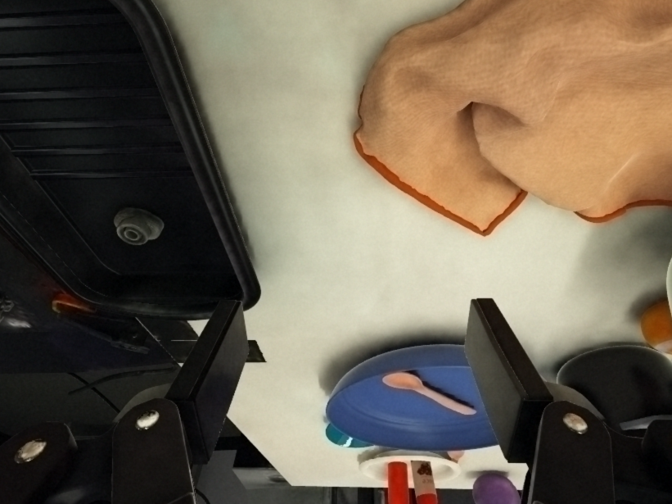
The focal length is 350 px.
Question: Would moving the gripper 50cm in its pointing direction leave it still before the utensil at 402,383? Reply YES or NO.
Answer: NO

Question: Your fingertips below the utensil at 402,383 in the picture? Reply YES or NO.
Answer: NO

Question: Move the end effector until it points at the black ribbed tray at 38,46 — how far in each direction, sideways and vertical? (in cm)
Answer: Left: 15.5cm, then up: 9.3cm

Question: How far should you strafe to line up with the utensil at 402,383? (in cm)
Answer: Right: 5.7cm

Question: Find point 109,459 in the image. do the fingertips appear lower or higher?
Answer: Higher

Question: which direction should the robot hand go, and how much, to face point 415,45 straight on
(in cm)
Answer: Right: 2.6cm, then up: 9.1cm

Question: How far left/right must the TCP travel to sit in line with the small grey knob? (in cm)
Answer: Left: 14.3cm

